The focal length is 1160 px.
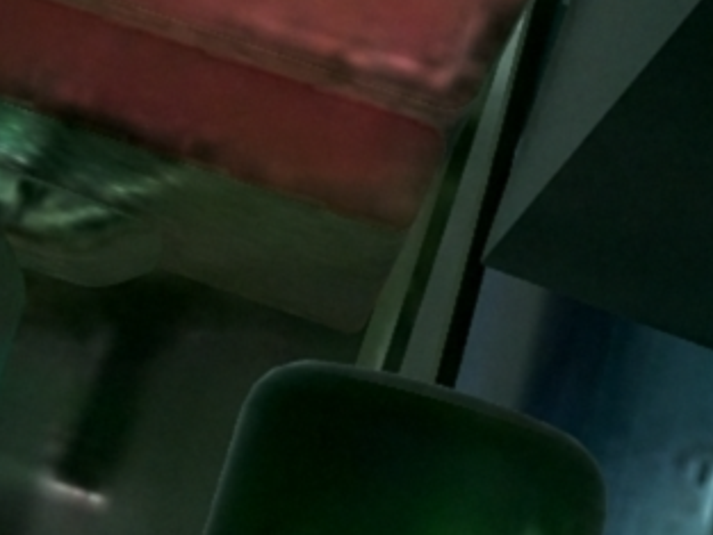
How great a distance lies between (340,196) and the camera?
0.271 meters

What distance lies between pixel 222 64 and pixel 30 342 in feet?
0.604

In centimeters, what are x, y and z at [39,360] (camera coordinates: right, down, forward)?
(-11.5, 3.4, 41.8)

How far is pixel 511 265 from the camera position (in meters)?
0.287

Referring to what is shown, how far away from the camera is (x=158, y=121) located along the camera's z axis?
0.890 ft

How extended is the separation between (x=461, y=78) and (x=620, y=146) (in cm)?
8.2

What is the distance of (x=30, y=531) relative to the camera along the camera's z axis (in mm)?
406

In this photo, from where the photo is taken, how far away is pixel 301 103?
0.275 m

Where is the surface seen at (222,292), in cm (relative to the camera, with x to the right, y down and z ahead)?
(-5.0, 0.9, 42.7)

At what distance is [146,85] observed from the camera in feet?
0.895

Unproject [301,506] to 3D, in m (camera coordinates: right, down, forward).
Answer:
(-0.011, 0.046, 0.228)

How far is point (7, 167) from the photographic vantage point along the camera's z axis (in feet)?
1.117

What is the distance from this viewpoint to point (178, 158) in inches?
10.66

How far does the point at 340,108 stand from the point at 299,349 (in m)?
0.166

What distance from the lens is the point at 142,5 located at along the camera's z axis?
0.884ft

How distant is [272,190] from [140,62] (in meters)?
0.045
